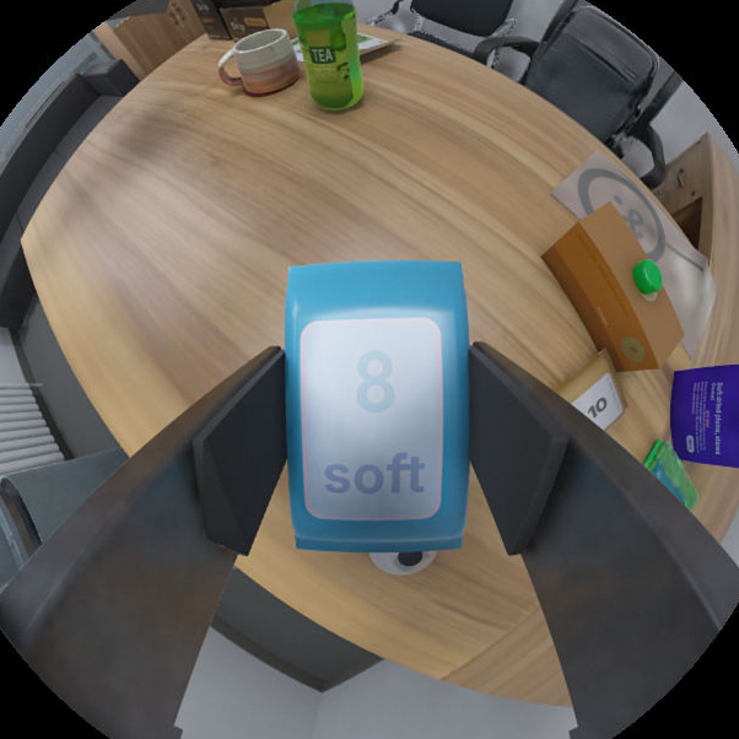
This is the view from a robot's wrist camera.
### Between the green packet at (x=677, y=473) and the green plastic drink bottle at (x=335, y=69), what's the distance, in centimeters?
They're about 60.6 centimeters apart.

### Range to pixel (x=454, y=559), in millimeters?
Roughly 252 millimeters.

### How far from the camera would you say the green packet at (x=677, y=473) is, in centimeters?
The green packet at (x=677, y=473) sits about 21.8 centimeters away.

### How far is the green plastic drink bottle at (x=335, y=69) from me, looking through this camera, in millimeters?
Roughly 209 millimeters.

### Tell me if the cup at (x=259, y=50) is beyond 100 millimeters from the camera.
Yes

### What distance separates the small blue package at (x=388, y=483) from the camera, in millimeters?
Its depth is about 77 millimeters.

